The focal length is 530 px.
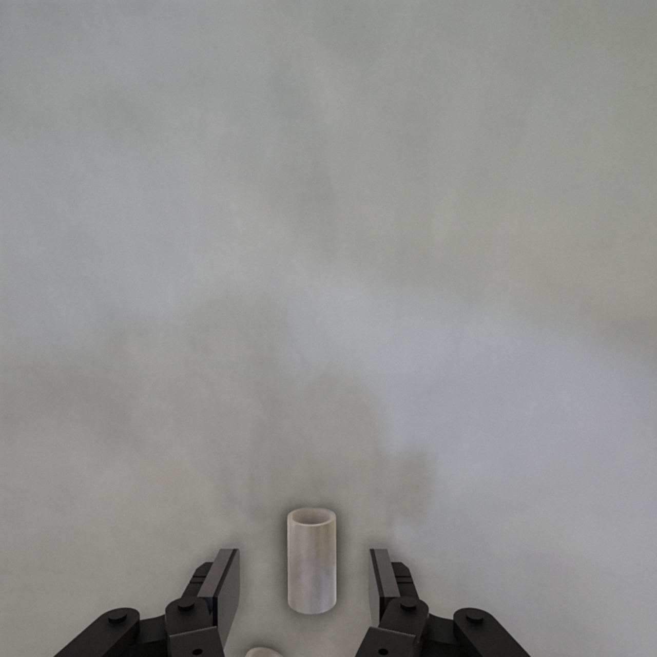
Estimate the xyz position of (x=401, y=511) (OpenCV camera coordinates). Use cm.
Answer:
(3.0, 7.5, 21.6)

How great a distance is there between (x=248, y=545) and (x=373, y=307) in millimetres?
112

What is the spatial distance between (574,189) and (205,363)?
164 mm

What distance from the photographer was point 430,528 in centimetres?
21.6

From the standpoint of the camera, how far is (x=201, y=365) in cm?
21.6

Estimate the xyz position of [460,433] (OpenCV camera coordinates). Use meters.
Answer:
(0.054, 0.043, 0.215)

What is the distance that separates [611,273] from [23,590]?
27.6 centimetres

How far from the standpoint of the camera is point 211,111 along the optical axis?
8.35 inches

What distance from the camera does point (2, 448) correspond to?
21.9cm

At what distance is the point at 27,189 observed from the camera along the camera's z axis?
0.215m

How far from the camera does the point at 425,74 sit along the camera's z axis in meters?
0.210

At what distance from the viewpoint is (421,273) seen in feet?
0.698

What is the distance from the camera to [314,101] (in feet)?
0.692

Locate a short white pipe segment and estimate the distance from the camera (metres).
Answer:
(302, 558), 0.200 metres

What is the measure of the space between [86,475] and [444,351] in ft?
0.516
